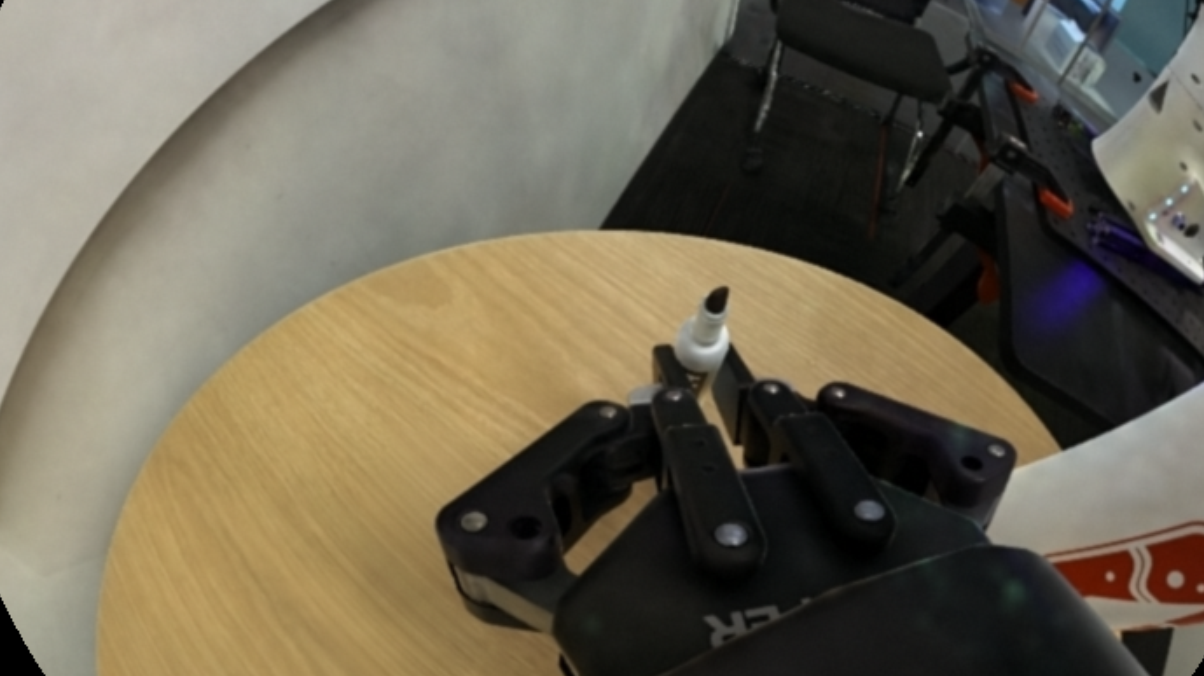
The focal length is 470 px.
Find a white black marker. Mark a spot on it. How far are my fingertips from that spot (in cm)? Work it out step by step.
Where the fingertips would meet: at (692, 367), depth ~ 17.0 cm
White black marker: at (696, 338), depth ~ 13.9 cm
Ahead = object depth - fingertip depth = 13.9 - 17.0 = -3.1 cm
Right of the fingertips ~ -0.4 cm
Down from the fingertips ~ -1.3 cm
Straight-line distance = sqrt(ahead**2 + right**2 + down**2) = sqrt((-3.1)**2 + (-0.4)**2 + (-1.3)**2) = 3.4 cm
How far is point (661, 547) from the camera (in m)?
0.074
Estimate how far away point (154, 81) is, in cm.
14.3
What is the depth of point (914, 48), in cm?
98.4
